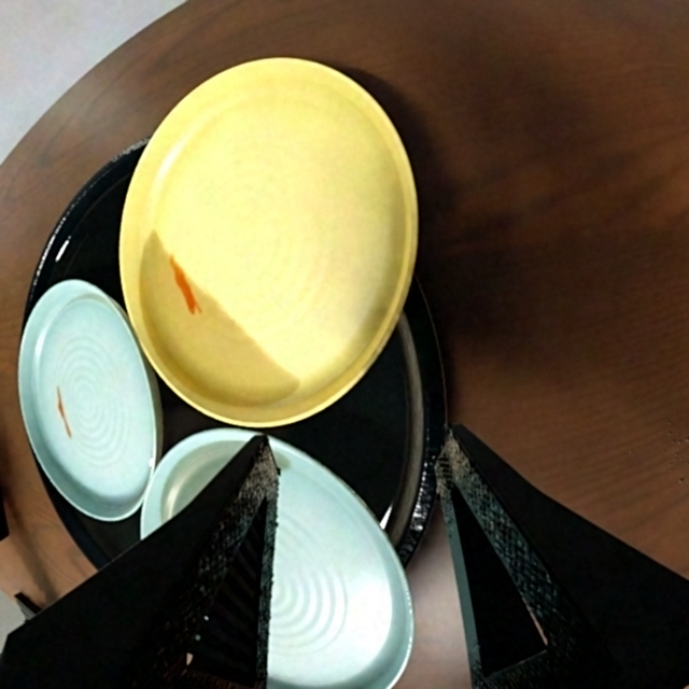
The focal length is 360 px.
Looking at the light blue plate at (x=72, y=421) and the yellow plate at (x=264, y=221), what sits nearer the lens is the yellow plate.
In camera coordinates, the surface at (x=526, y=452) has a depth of 6.1 inches.
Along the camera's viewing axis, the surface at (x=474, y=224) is 6.3 inches out.
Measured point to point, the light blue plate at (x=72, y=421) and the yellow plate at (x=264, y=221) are 9.1 inches apart.
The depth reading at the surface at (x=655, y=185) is 5.1 inches.
